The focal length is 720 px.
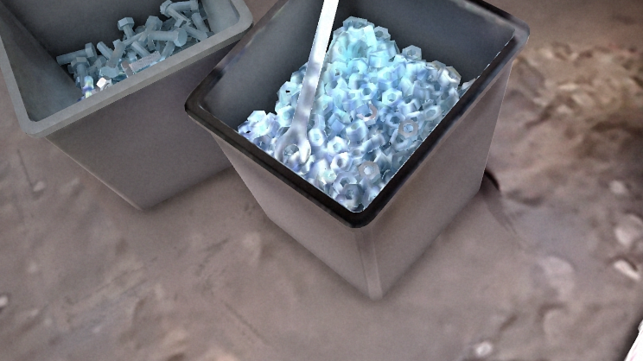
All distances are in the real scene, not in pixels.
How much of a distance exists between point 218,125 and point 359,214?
8.5cm

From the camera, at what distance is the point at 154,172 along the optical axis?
0.437 meters

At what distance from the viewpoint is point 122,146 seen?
40.0 centimetres

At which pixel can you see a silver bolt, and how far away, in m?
(151, 56), 0.445 m

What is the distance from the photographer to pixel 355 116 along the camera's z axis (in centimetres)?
37.2

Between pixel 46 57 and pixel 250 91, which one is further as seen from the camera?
pixel 46 57

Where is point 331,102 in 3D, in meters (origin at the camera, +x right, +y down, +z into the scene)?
(0.005, -0.041, 0.378)

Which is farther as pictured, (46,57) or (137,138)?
(46,57)

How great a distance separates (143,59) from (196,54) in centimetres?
9.7

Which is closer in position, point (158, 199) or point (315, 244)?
point (315, 244)

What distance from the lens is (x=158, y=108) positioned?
0.388 m

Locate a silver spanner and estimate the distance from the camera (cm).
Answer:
[321, 45], 36.8 cm

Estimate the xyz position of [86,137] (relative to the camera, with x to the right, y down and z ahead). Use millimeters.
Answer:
(-123, -22, 379)

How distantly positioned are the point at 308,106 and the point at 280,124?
0.072 ft

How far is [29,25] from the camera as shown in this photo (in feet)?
1.459

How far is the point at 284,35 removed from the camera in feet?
1.235

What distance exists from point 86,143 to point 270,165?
0.393 ft

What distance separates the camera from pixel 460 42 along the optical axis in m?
0.363

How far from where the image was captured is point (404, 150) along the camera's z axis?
1.165 feet
